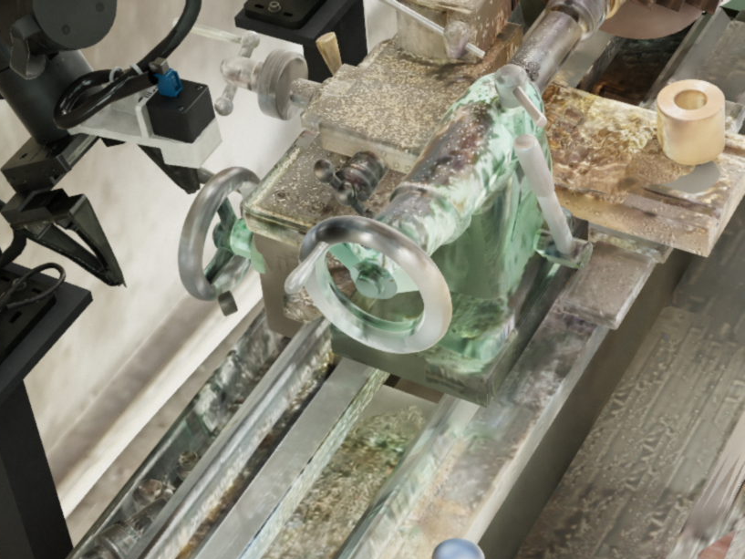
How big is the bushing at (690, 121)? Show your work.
Actual span: about 6.9 cm
Endpoints: (690, 79), (690, 165)
Span in the image = 165 - 79 = 86 px
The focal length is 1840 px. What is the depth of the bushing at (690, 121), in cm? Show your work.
Distance = focal length * actual span / span in the image = 1840 * 6.9 / 86 = 147.6 cm
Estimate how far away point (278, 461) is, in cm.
136.5
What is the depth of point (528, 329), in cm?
139.1
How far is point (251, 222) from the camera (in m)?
1.532
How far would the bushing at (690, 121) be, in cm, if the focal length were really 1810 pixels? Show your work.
Distance = focal length * actual span / span in the image = 1810 * 6.9 / 86 = 145.2 cm
